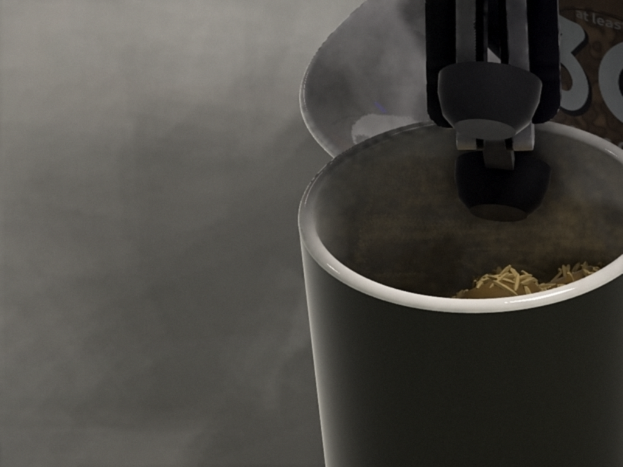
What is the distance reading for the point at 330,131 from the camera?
0.751 metres

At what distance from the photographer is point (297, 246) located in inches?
30.29

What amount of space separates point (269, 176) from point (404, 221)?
169 millimetres

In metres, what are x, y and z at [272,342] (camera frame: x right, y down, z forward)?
(-0.011, 0.032, 0.726)

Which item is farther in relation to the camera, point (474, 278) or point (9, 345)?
point (9, 345)

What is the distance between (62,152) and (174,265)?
83mm

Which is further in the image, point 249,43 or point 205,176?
point 249,43

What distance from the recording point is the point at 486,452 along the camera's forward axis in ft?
1.918

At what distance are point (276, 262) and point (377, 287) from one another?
19.4cm

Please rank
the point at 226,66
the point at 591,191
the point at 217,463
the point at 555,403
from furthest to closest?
the point at 226,66 > the point at 217,463 > the point at 591,191 > the point at 555,403

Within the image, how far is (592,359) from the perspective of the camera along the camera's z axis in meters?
0.578

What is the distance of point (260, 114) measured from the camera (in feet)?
2.758

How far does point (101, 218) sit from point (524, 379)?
9.81 inches

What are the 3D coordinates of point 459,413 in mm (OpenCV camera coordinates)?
(35, 42, 579)

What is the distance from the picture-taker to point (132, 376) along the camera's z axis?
28.20 inches

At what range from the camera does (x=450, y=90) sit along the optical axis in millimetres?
555

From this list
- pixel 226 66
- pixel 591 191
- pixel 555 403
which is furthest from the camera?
pixel 226 66

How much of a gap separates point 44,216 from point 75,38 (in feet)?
0.398

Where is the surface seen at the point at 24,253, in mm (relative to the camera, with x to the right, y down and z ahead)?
(-90, 6, 776)

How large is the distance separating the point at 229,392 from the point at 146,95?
0.590 feet

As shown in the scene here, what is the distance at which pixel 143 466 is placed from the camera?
0.680 meters

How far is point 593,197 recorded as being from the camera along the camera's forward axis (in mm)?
627
